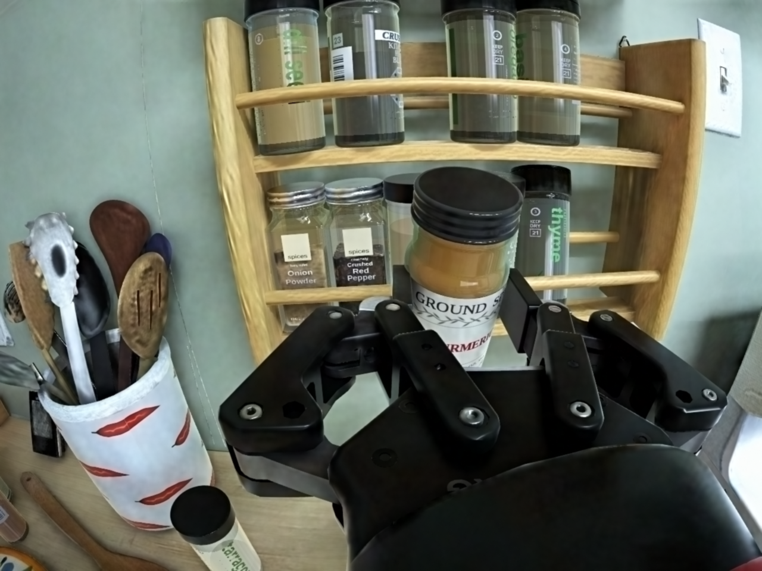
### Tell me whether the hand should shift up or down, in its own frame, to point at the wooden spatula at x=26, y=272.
down

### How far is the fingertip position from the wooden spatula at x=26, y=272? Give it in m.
0.37

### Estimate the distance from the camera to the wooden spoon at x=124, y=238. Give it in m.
0.32

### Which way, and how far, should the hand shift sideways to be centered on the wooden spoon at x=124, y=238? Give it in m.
left 0.28

